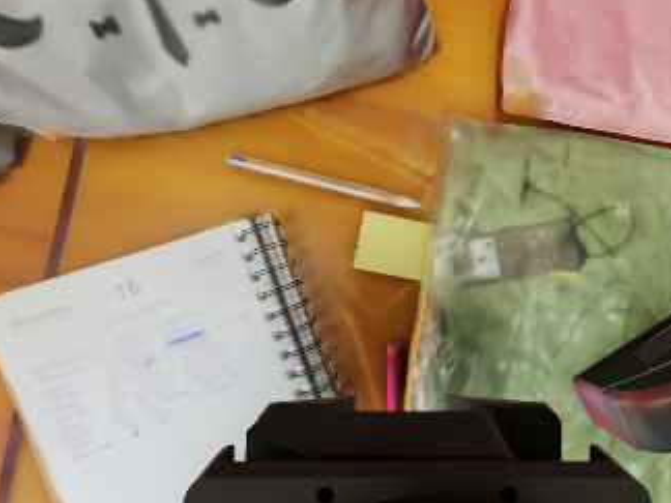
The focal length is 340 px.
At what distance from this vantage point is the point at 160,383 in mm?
216

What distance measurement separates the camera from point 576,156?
197mm

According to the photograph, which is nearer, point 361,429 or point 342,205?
point 361,429

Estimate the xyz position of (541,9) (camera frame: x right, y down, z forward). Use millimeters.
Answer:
(122, -142, 174)

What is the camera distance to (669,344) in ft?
0.57

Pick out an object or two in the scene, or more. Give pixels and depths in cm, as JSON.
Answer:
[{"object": "pink pen", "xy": [394, 354], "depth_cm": 21.6}]

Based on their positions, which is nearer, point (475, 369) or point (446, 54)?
point (475, 369)

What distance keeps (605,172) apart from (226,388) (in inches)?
10.88

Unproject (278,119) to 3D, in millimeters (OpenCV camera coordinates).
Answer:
(-32, -86, 223)

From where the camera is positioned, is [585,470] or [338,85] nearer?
[585,470]

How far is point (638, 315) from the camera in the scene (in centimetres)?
19.6

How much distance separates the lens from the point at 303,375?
206 mm

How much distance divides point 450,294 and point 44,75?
22.5cm

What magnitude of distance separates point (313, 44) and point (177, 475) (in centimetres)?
25.0

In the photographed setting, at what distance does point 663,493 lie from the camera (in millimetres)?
200

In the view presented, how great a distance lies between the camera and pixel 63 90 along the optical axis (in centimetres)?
17.7

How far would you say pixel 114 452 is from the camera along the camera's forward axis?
0.714ft

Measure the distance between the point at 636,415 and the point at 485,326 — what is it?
88 millimetres
